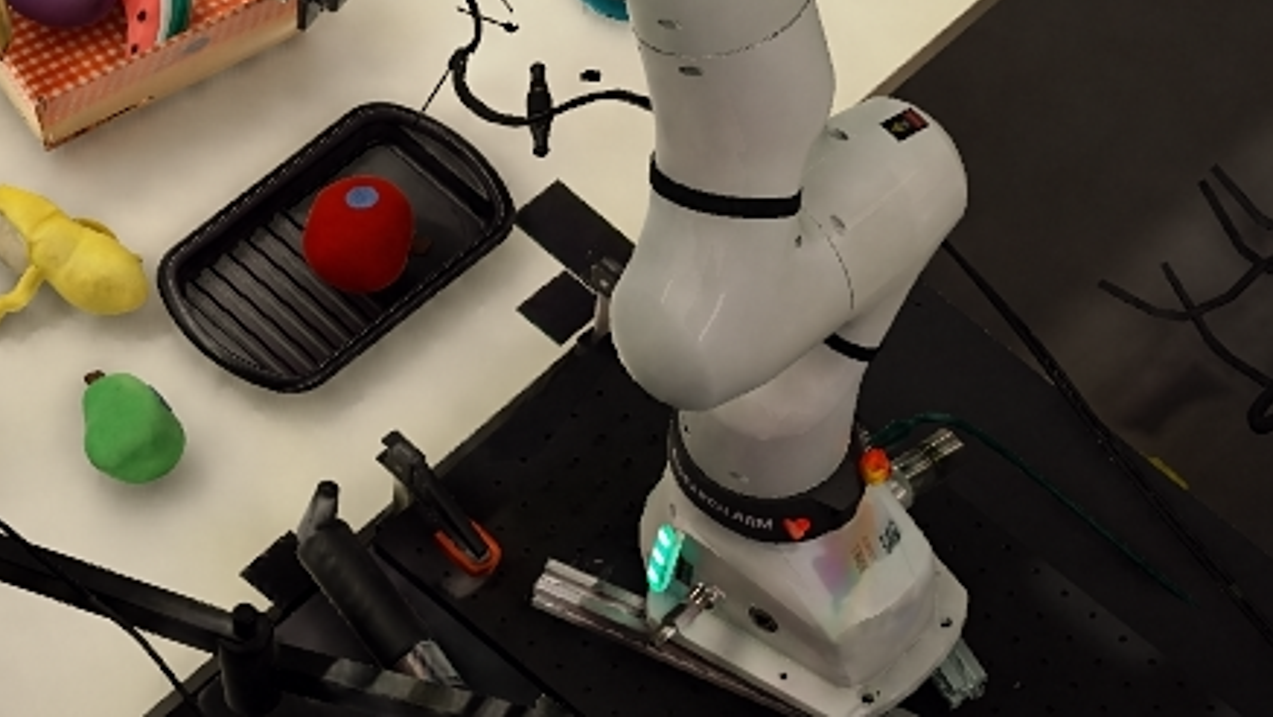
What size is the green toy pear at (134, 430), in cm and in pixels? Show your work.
Actual size ≈ 7.3 cm
Edge pixels: (134, 376), (134, 483)
Size in pixels = 483 - 376 = 107 px
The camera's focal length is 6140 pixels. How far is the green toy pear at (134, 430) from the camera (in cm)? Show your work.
Depth = focal length × actual size / size in pixels = 6140 × 7.3 / 107 = 418.9 cm
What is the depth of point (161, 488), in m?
4.197
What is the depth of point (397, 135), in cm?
437.2
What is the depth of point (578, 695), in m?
4.030
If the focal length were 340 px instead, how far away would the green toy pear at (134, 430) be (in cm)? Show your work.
Depth = focal length × actual size / size in pixels = 340 × 7.3 / 107 = 23.2 cm
